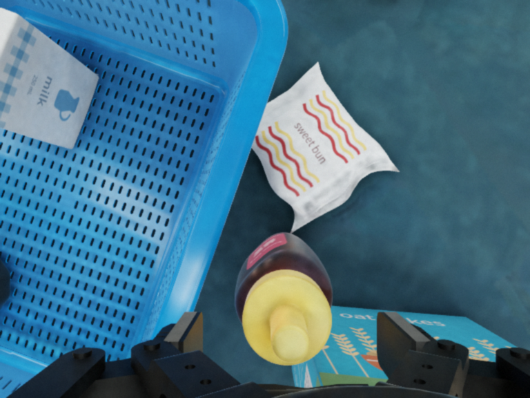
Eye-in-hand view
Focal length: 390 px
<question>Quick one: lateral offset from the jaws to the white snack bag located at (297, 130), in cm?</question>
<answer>1.4 centimeters right.</answer>
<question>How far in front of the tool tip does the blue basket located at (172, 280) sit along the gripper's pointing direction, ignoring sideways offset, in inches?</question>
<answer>2.1 inches.</answer>
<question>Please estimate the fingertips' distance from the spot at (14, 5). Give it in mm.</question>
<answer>336 millimeters.</answer>
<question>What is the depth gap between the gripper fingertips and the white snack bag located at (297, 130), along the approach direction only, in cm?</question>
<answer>12.8 centimeters.</answer>
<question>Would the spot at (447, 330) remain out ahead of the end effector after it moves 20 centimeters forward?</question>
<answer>No.</answer>
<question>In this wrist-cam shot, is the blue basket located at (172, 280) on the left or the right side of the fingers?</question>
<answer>Left.</answer>
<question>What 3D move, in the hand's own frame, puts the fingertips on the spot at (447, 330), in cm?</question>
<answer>12.0 centimeters right, 3.7 centimeters down, 11.5 centimeters forward.</answer>
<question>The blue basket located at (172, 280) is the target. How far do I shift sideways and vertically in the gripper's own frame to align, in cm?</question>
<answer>6.2 centimeters left, 1.2 centimeters up.</answer>
